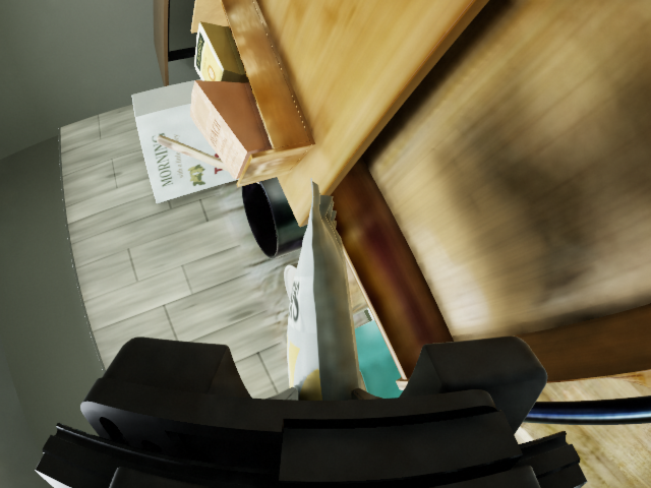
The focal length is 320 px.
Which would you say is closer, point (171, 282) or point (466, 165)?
point (466, 165)

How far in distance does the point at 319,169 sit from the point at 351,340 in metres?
0.176

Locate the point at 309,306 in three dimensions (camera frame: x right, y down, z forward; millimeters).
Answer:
(-6, 25, 126)

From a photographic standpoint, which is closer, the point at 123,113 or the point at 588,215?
the point at 588,215

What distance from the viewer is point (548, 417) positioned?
0.614ft

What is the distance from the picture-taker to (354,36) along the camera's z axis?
17.9 cm

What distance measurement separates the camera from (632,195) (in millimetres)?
139

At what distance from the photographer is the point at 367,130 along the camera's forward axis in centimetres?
20.4

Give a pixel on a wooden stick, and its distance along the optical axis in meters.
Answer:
(178, 146), 0.358 meters

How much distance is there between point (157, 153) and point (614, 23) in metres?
0.524

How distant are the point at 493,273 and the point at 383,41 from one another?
0.214 m

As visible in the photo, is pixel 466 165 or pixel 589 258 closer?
pixel 589 258

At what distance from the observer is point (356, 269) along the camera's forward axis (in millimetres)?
326

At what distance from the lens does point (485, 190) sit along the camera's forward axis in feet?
0.811

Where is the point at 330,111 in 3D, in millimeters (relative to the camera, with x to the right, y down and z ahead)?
(3, -101, 233)

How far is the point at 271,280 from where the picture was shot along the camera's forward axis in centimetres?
54.6

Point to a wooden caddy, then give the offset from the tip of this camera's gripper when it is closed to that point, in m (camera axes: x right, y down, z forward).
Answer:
(251, 53), offset (-0.067, -0.248, 0.107)

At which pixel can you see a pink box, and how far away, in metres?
(222,107), 0.236 metres

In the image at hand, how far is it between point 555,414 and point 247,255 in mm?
494

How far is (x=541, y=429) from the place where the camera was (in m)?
0.276
